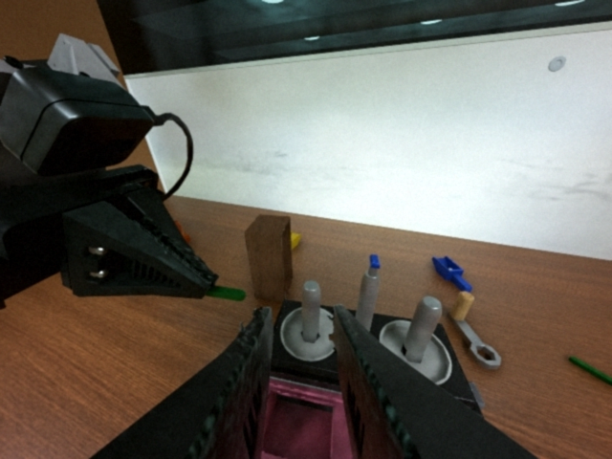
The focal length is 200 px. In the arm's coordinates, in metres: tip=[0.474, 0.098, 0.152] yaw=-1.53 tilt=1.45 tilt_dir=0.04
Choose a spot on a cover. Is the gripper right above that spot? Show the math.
Cover: at (269, 280)
Spot straight below the gripper: (304, 389)
Error right in the image ≈ -0.050 m
Error up in the image ≈ 0.173 m
Image right, in the arm's axes = (cos(yaw), sin(yaw)) = (cos(-1.53), sin(-1.53)) = (0.041, -0.999)
Image up, in the arm's axes = (-sin(yaw), cos(yaw)) = (0.999, 0.041)
Move = error right × image right + error up × image up = -0.050 × (0.041, -0.999) + 0.173 × (0.999, 0.041) = (0.171, 0.057) m
Target = tip + move = (0.474, 0.098) + (0.171, 0.057) = (0.645, 0.155) m
Distance to move = √(0.171² + 0.057²) = 0.180 m
Lined up (within 0.02 m)? 0.180 ≥ 0.02, so no
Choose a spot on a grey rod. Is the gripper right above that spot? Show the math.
Grey rod: at (309, 316)
Spot straight below the gripper: (304, 389)
Error right in the image ≈ 0.004 m
Error up in the image ≈ 0.025 m
Image right, in the arm's axes = (cos(yaw), sin(yaw)) = (cos(-1.53), sin(-1.53)) = (0.041, -0.999)
Image up, in the arm's axes = (-sin(yaw), cos(yaw)) = (0.999, 0.041)
Move = error right × image right + error up × image up = 0.004 × (0.041, -0.999) + 0.025 × (0.999, 0.041) = (0.025, -0.003) m
Target = tip + move = (0.474, 0.098) + (0.025, -0.003) = (0.499, 0.095) m
Distance to move = √(0.025² + (-0.003)²) = 0.025 m
Lined up (within 0.02 m)? 0.025 ≥ 0.02, so no
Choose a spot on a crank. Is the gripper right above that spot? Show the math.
Crank: at (455, 317)
Spot straight below the gripper: (304, 389)
Error right in the image ≈ 0.213 m
Error up in the image ≈ 0.124 m
Image right, in the arm's axes = (cos(yaw), sin(yaw)) = (cos(-1.53), sin(-1.53)) = (0.041, -0.999)
Image up, in the arm's axes = (-sin(yaw), cos(yaw)) = (0.999, 0.041)
Move = error right × image right + error up × image up = 0.213 × (0.041, -0.999) + 0.124 × (0.999, 0.041) = (0.133, -0.208) m
Target = tip + move = (0.474, 0.098) + (0.133, -0.208) = (0.607, -0.110) m
Distance to move = √(0.133² + (-0.208)²) = 0.247 m
Lined up (within 0.02 m)? 0.247 ≥ 0.02, so no
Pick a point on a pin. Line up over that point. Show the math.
Pin: at (227, 293)
Spot straight below the gripper: (304, 389)
Error right in the image ≈ -0.052 m
Error up in the image ≈ 0.042 m
Image right, in the arm's axes = (cos(yaw), sin(yaw)) = (cos(-1.53), sin(-1.53)) = (0.041, -0.999)
Image up, in the arm's axes = (-sin(yaw), cos(yaw)) = (0.999, 0.041)
Move = error right × image right + error up × image up = -0.052 × (0.041, -0.999) + 0.042 × (0.999, 0.041) = (0.040, 0.054) m
Target = tip + move = (0.474, 0.098) + (0.040, 0.054) = (0.514, 0.152) m
Distance to move = √(0.040² + 0.054²) = 0.067 m
Already lined up (within 0.02 m)? 0.067 ≥ 0.02, so no
